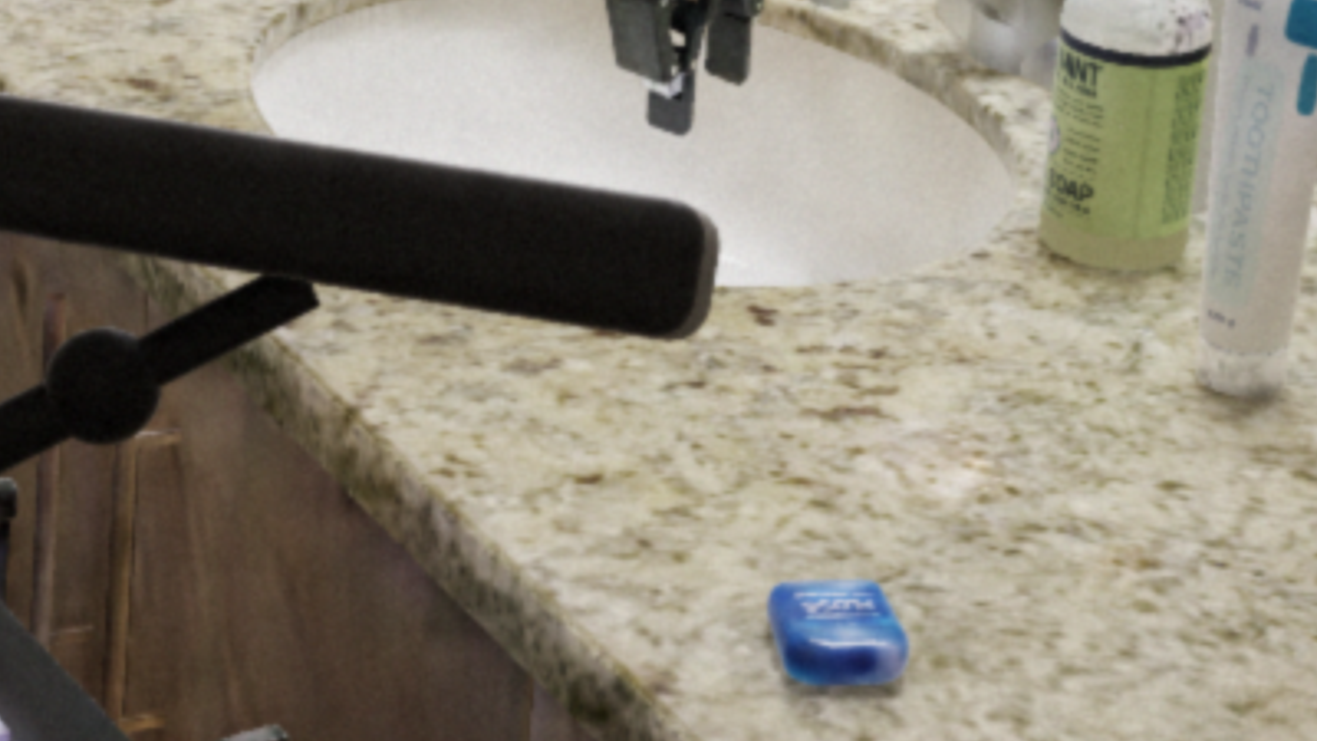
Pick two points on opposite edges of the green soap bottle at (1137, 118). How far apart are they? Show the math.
Physical size ≈ 6.7 cm
Edges: (1050, 109), (1201, 126)
Size in the image = √((1201 - 1050)² + (126 - 109)²) = 152 px
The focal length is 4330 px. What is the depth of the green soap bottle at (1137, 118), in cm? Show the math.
Depth = focal length × physical size / size in the image = 4330 × 6.7 / 152 = 190.9 cm
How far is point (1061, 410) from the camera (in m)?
1.78
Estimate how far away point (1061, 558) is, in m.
1.66
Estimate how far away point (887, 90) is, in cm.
224.1
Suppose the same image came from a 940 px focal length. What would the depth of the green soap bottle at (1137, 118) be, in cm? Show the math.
Depth = focal length × physical size / size in the image = 940 × 6.7 / 152 = 41.4 cm
